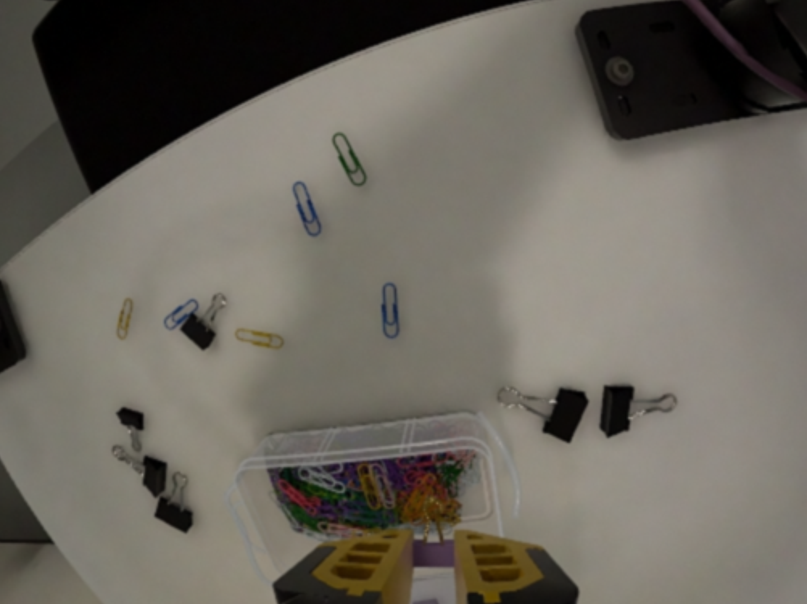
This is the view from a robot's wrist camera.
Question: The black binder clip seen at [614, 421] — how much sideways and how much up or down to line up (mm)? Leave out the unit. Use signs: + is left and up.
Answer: -100, +3

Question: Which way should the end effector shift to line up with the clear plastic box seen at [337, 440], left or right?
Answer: left

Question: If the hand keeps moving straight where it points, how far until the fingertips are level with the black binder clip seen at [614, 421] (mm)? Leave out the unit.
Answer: 101

